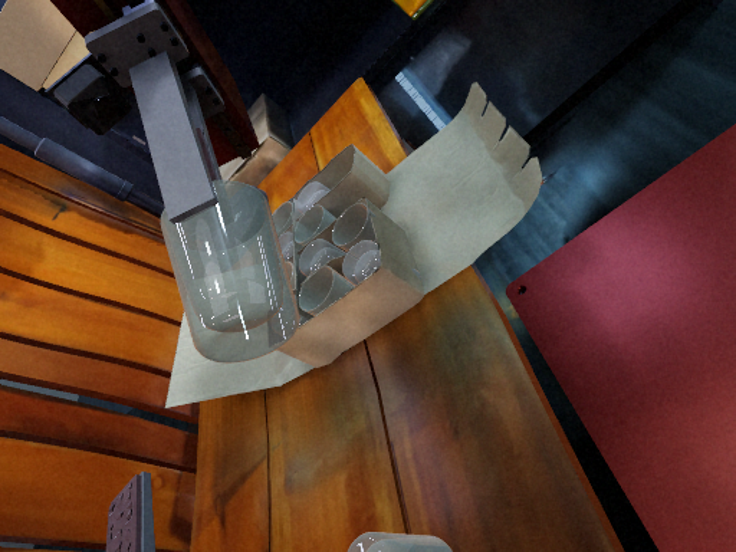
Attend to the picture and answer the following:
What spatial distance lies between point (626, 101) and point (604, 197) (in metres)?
0.229

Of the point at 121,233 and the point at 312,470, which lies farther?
the point at 121,233

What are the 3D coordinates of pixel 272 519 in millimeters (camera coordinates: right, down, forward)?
(-91, 232, 437)

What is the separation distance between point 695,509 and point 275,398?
400 mm

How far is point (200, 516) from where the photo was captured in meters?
0.515

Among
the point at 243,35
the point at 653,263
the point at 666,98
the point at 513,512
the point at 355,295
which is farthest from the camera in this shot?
the point at 243,35

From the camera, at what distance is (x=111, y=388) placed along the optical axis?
0.563m

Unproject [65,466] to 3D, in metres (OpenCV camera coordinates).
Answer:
(-0.311, 0.196, 0.472)

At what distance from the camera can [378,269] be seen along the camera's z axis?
15.54 inches

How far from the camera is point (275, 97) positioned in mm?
1085

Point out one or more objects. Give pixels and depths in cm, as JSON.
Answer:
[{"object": "clear cup", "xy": [240, 266], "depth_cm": 17.5}, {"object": "open cardboard box", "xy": [443, 226], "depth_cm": 45.9}, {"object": "dark grey stand", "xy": [120, 193], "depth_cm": 72.0}]

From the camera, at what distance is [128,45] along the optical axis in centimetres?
21.3

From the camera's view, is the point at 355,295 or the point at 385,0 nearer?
the point at 355,295

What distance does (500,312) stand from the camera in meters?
0.379

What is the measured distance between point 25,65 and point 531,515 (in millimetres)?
851

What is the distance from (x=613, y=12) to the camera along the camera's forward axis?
2.786 feet

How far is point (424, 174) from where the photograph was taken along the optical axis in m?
0.519

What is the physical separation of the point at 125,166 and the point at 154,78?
69.2 cm
